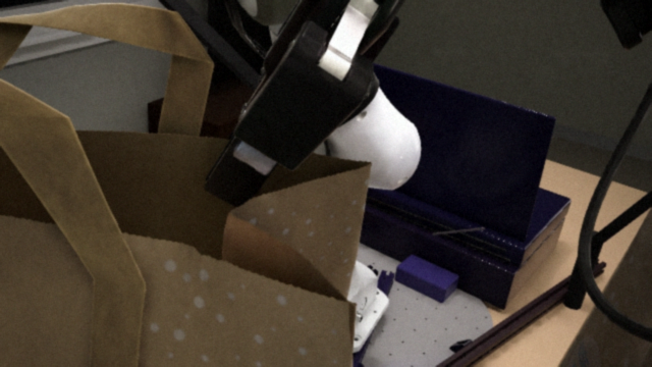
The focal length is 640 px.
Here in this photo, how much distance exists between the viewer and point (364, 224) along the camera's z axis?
1308 millimetres

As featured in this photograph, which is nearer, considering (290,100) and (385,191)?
(290,100)

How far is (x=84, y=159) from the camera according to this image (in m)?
0.230

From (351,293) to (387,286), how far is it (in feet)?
0.652

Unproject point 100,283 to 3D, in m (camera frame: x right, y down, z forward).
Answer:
(-0.086, 0.038, 0.245)

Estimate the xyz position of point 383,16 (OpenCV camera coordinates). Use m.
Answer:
(0.019, -0.055, 0.210)

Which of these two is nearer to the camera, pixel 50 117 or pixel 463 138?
pixel 50 117

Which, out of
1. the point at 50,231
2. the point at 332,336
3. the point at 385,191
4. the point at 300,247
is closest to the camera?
the point at 332,336

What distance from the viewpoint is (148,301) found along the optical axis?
0.246 metres

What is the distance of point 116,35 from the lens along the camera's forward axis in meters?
0.292

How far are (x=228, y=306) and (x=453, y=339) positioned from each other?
0.926 m

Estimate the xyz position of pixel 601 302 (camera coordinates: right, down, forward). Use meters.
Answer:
(0.098, 0.042, 0.227)

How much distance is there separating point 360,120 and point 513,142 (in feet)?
1.314

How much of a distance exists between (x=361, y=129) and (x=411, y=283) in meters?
0.488

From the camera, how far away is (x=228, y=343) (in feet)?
0.764

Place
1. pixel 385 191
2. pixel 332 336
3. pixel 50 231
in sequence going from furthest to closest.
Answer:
pixel 385 191 → pixel 50 231 → pixel 332 336

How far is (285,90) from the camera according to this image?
0.204 metres

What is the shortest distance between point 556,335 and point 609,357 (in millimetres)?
884

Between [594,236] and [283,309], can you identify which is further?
[594,236]

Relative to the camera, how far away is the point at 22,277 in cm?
24.8

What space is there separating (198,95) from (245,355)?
0.126 m

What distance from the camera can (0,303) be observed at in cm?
25.0

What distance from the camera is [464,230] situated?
114.6 cm
